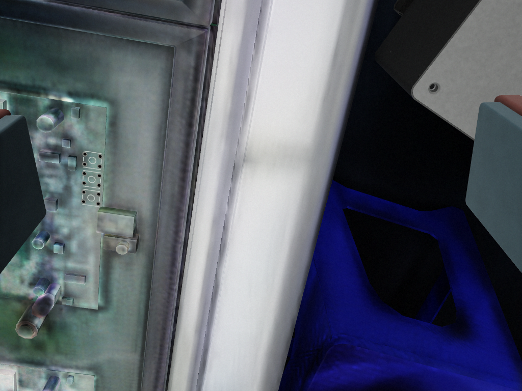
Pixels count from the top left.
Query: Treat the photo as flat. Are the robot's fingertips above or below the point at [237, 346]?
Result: Above
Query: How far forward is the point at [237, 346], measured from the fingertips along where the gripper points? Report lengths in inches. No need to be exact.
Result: 4
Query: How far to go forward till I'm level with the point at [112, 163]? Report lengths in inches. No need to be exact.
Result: 4
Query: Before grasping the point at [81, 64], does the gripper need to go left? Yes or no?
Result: Yes
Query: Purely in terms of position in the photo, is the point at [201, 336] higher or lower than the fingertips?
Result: Lower
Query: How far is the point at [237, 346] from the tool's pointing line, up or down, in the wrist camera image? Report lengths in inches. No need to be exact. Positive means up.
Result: -5
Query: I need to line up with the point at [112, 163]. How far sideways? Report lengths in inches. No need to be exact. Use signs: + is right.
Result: -2
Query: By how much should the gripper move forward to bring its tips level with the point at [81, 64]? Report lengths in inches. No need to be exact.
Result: 4
